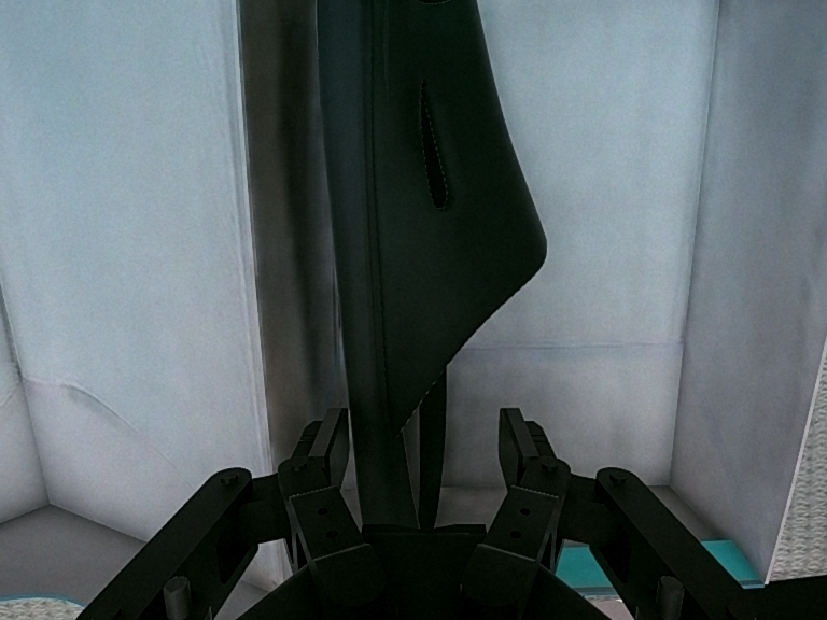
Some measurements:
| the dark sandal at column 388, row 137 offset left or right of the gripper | Left 12 mm. |
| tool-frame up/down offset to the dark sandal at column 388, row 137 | Up 106 mm. |
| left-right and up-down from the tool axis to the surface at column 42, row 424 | Left 222 mm, down 48 mm. |
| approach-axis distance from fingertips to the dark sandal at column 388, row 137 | 6 mm. |
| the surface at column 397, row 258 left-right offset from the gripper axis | Left 9 mm. |
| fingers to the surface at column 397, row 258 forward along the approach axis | 6 mm. |
